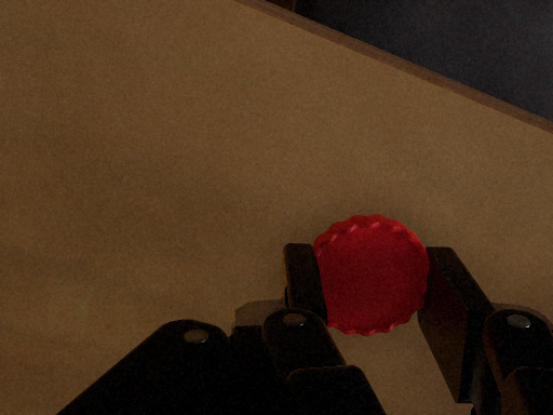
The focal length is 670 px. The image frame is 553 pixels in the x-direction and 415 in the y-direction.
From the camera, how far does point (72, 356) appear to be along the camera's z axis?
214mm

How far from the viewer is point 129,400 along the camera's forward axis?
100mm

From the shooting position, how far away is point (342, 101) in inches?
7.32

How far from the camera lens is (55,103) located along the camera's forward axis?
18.3 cm

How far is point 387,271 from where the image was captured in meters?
0.17

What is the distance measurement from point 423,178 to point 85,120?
0.10 meters

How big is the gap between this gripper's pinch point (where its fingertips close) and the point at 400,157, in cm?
4.1

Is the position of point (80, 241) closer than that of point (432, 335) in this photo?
No

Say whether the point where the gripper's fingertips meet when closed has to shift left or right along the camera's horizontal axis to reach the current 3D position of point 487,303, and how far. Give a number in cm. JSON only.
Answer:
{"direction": "right", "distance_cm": 2.1}

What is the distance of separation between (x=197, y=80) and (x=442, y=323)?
0.09m

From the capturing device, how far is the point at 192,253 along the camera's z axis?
0.20 metres

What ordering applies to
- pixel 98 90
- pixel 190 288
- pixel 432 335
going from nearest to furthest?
pixel 432 335, pixel 98 90, pixel 190 288

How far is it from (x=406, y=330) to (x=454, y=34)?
10.75 inches

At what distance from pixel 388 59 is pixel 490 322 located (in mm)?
91

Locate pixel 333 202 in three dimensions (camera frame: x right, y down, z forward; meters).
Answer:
(0.017, -0.001, 0.197)

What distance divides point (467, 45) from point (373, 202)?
0.28 metres

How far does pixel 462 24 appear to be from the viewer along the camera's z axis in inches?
16.85

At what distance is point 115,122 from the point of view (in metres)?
0.19

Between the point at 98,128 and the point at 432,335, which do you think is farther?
the point at 98,128

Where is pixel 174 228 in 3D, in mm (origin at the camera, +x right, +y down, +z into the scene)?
(-30, 6, 199)

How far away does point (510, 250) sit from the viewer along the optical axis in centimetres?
20.6

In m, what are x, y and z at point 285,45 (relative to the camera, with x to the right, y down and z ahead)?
(0.002, -0.044, 0.180)

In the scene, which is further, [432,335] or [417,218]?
[417,218]

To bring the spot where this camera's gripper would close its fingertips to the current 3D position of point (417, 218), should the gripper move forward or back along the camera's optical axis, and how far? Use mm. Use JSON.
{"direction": "forward", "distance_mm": 29}

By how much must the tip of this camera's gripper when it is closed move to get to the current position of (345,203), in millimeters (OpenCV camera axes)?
(-2, -19, 26)

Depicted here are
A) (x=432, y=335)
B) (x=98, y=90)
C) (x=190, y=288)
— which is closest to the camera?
(x=432, y=335)

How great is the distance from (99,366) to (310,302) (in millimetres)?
107
